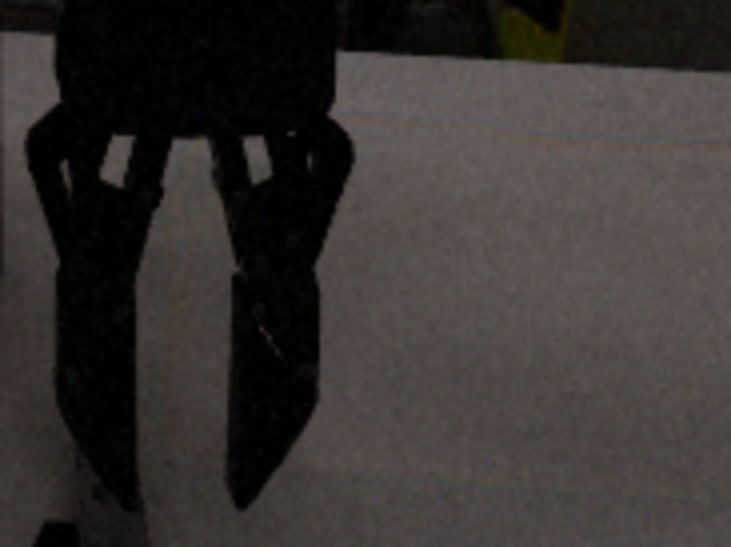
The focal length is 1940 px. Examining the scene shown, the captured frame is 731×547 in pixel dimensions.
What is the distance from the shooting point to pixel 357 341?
793 mm

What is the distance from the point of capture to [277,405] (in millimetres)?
596

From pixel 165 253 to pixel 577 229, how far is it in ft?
0.626

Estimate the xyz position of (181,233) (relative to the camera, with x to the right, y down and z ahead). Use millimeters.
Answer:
(-82, -18, 861)

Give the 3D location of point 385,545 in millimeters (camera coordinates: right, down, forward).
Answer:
(7, 94, 675)

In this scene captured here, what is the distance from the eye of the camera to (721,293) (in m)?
0.856

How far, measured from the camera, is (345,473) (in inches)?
27.97

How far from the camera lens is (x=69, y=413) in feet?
1.914

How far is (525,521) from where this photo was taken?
695 millimetres

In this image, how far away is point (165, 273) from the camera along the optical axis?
0.828 m

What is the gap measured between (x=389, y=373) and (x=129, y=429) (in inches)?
7.95

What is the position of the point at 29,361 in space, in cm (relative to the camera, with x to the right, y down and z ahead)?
(-13.2, 3.5, 75.7)

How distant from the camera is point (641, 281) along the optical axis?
859mm

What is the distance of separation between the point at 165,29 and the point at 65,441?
217 mm

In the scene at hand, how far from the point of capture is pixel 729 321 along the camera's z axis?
0.835 m
